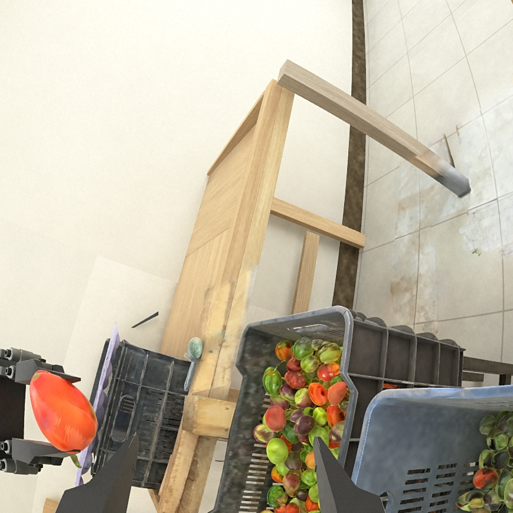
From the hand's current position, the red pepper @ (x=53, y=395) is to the left.
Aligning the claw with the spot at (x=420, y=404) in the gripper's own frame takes 24 centimetres right and 21 centimetres down.
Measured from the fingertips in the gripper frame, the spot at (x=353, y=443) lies 16 centimetres right, 29 centimetres down and 24 centimetres forward.
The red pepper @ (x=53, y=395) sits 14 centimetres from the camera.
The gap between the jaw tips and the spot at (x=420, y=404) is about 39 centimetres.
